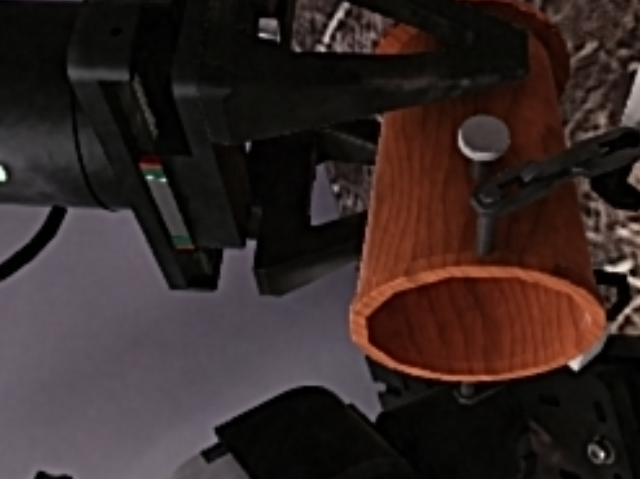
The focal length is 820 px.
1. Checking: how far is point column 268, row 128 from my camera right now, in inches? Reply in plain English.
Around 7.5 in.
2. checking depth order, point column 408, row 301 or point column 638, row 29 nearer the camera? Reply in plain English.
Point column 408, row 301 is closest.
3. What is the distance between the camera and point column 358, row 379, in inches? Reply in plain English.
24.3 in, roughly.
